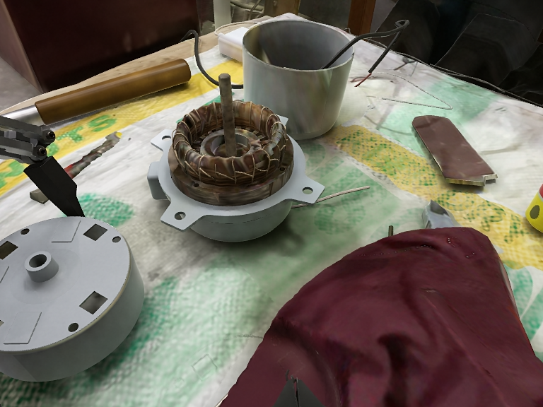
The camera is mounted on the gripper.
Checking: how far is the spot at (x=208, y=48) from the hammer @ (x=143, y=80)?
6.4 inches.
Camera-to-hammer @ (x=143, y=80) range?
18.7 inches.
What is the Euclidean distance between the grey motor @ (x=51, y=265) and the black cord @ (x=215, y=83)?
12.6 inches.
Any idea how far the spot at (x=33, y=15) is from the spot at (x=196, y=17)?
18.9 inches.
